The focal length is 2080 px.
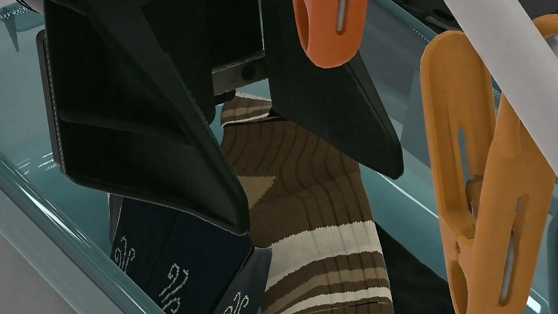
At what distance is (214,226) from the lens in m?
0.97

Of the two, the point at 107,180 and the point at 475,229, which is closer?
the point at 475,229

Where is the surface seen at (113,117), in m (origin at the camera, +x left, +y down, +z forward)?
(0.053, -0.013, 0.665)

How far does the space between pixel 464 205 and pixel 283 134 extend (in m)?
0.68

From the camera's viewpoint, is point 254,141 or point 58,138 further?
point 254,141

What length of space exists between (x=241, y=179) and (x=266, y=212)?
29 mm

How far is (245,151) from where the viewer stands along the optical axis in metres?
1.08

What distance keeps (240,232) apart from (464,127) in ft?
0.81

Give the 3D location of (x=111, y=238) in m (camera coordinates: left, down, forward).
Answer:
(0.086, 0.042, 1.066)

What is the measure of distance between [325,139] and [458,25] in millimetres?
526

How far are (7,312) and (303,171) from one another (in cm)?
16.7

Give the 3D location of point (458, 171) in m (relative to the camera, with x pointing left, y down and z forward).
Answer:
(-0.035, 0.003, 0.401)

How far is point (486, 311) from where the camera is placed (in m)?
0.40

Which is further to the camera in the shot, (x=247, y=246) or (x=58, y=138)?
(x=247, y=246)

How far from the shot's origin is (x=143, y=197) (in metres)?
0.67

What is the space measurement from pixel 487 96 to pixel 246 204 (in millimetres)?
243

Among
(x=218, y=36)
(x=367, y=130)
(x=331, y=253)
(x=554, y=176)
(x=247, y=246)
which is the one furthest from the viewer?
(x=331, y=253)

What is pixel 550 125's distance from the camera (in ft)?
1.09

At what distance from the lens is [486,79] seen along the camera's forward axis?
1.308ft

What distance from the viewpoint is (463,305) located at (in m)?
0.41

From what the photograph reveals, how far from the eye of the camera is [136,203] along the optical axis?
1.02 metres

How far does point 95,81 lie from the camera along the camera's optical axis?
2.241 ft

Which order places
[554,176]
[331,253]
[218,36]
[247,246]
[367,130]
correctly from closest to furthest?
[554,176] < [367,130] < [218,36] < [247,246] < [331,253]
